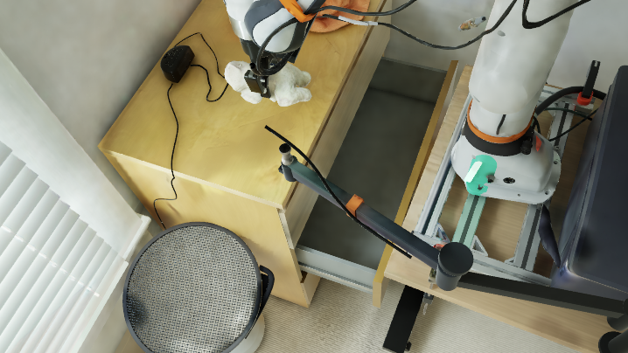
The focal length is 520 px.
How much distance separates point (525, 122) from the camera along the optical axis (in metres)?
0.955

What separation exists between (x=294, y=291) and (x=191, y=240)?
425 mm

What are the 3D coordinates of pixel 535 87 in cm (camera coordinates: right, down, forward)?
(33.7, -13.5, 79.4)

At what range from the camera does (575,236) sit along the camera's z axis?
36.38 inches

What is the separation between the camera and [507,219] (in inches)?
43.77

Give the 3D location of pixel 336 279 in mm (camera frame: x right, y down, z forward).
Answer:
(63, 291, 1476)

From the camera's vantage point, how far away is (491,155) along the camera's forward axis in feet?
3.368

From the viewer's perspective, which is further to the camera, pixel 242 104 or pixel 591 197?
pixel 242 104

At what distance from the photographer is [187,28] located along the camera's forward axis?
4.794 ft

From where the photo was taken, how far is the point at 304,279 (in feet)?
5.163

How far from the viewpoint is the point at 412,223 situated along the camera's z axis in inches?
44.47

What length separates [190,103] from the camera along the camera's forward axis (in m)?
1.315

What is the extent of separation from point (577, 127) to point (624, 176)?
30.6 cm

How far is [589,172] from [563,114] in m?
0.232

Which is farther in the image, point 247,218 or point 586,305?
point 247,218

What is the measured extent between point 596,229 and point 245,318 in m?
0.855

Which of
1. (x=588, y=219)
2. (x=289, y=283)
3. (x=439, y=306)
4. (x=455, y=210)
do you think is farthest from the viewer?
(x=439, y=306)
